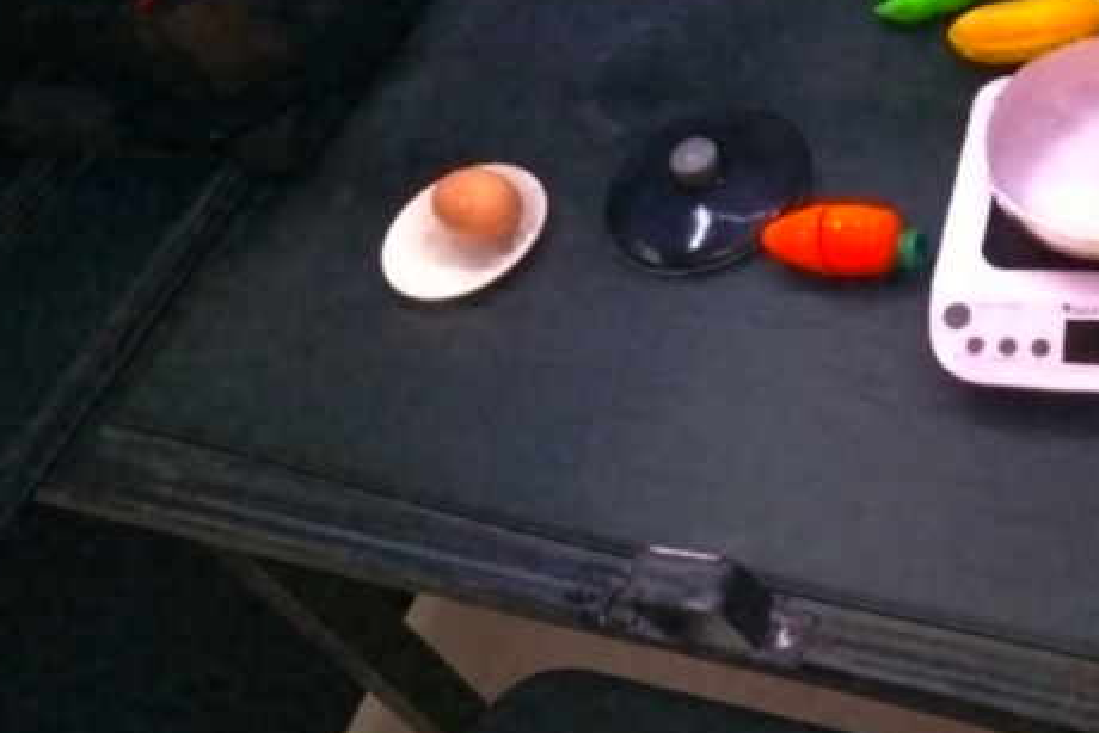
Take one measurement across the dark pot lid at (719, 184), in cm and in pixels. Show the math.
True size ≈ 12.0 cm
Edge pixels: (609, 240), (804, 142)
Apparent size = √((804 - 609)² + (240 - 142)²) = 218 px
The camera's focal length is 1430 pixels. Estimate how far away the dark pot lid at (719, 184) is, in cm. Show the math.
Distance from the camera = focal length · true size / apparent size = 1430 · 12.0 / 218 = 78.7 cm
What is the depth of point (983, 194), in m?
0.686
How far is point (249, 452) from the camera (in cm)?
75.2
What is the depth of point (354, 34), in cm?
92.1
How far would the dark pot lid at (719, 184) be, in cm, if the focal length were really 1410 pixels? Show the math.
Distance from the camera = focal length · true size / apparent size = 1410 · 12.0 / 218 = 77.6 cm
